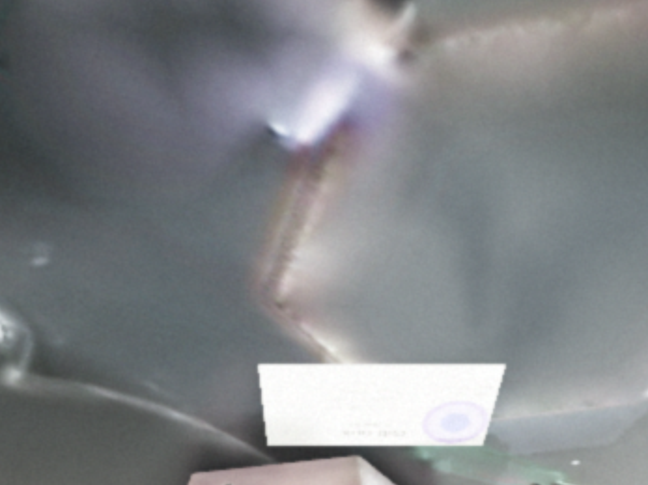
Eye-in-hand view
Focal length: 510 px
Query: Estimate how far the white paper card sits to the left or right of the gripper tips. (Unit: cm) Leave out the unit. Count right as positive.
Result: 1.4
Query: how much do we shift the wrist sideways to center the fingers on the spot at (279, 472)
(Unit: cm) Leave out the unit. Count right as positive.
Result: -4.0
Query: What tool-frame translation puts the tip on the spot at (262, 388) (cm)? Leave out the unit. Count right and up and forward as positive.
Result: -4.4, 2.2, 2.3
Query: Seen from my wrist camera, is the white paper card above or below my line, and how far (cm)? Leave out the unit. Count up as positive.
Result: 1.3
Query: How far to go forward till I'm level with the white paper card (cm)? Leave out the unit.
Result: 2.7
Query: Project the fingertip-to-spot at (279, 472) vector onto the approach axis: how long is it (cm)? Leave out the unit.
Result: 3.9
